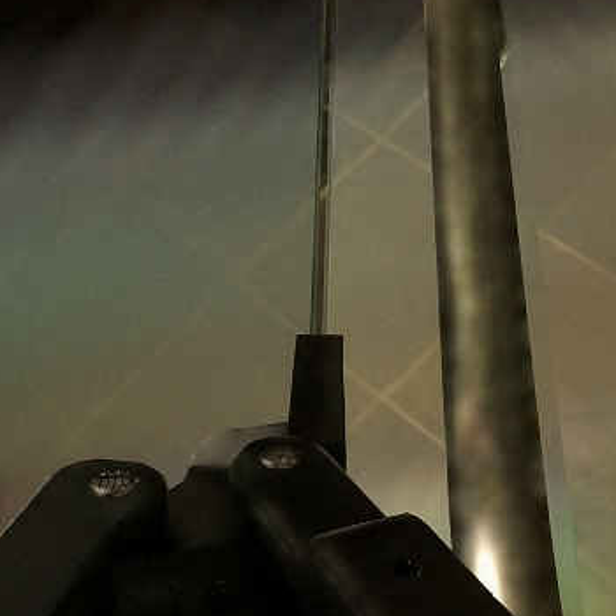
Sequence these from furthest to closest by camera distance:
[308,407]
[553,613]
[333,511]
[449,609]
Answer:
[553,613], [308,407], [333,511], [449,609]

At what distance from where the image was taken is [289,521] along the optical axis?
4.28 inches

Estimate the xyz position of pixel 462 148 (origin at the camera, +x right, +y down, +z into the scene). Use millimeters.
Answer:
(35, -36, 234)

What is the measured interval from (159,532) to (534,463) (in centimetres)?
9.8

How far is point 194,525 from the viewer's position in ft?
0.39

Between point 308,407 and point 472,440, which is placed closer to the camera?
point 308,407

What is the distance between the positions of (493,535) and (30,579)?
10.6 cm

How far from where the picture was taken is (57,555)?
104 mm

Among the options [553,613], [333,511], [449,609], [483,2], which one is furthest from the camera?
[483,2]

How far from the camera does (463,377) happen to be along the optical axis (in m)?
0.20

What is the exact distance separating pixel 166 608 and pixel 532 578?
8.8 cm

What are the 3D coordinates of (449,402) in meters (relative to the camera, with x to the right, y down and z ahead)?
(0.028, 0.018, 0.205)

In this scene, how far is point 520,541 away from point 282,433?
6.7 cm

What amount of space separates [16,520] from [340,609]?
0.04 metres

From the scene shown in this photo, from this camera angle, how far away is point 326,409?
0.14 m

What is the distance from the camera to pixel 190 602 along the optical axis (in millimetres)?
117

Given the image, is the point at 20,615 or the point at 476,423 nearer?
the point at 20,615

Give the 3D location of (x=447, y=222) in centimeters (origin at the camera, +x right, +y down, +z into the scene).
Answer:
(3.0, -1.9, 22.6)

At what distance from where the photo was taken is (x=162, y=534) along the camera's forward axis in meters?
0.12

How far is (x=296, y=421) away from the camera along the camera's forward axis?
0.14m

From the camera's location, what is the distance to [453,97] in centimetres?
24.3
